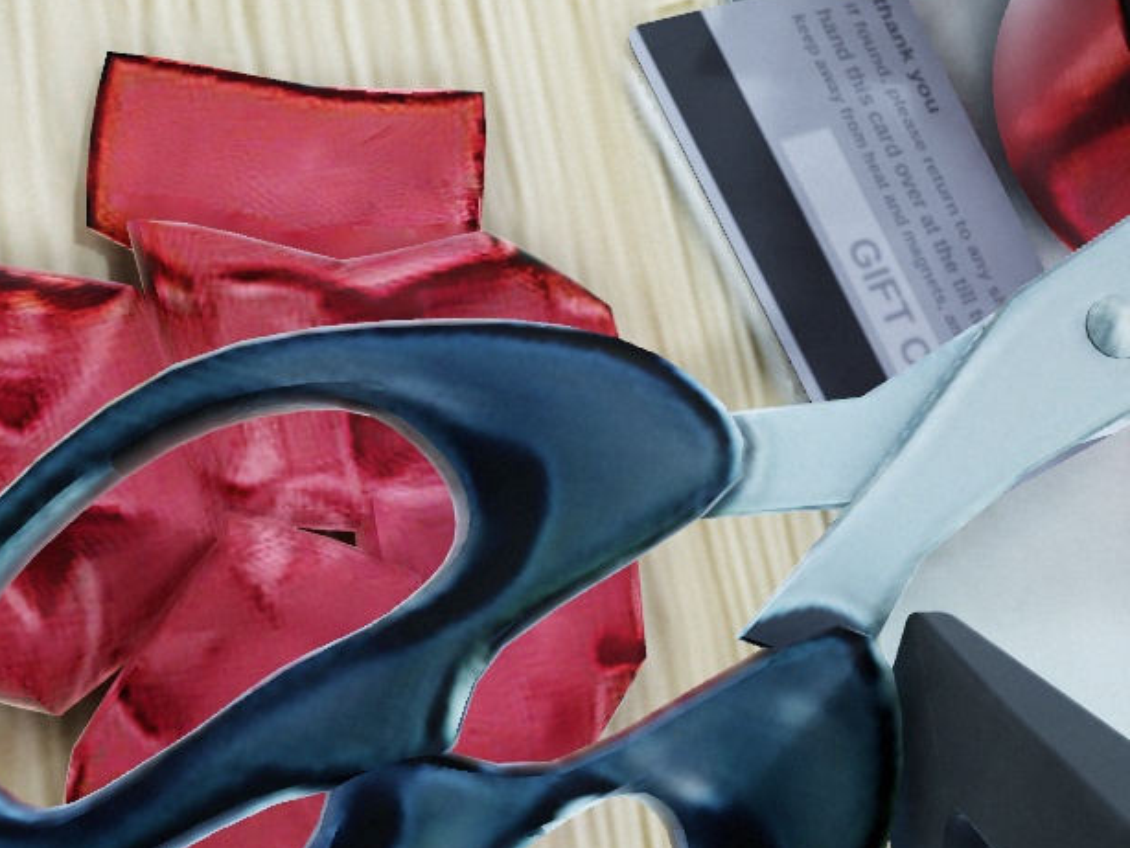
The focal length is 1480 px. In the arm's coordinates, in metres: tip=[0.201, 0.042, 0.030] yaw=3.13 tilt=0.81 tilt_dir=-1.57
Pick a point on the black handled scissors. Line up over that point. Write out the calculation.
Black handled scissors: at (525, 433)
Spot straight below the gripper: (402, 663)
Gap right in the picture ≈ 0.009 m
Gap up in the picture ≈ 0.016 m
Picture right, in the arm's axes = (cos(yaw), sin(yaw)) = (cos(3.13), sin(3.13)) = (-1.000, 0.012)
Picture up, in the arm's axes = (-sin(yaw), cos(yaw)) = (-0.012, -1.000)
Move = gap right × picture right + gap up × picture up = 0.009 × (-1.000, 0.012) + 0.016 × (-0.012, -1.000) = (-0.009, -0.016) m
Target = tip + move = (0.201, 0.042) + (-0.009, -0.016) = (0.192, 0.026) m
Distance to move = √((-0.009)² + (-0.016)²) = 0.018 m
Lined up before the move (within 0.02 m)? 0.018 < 0.02, so yes
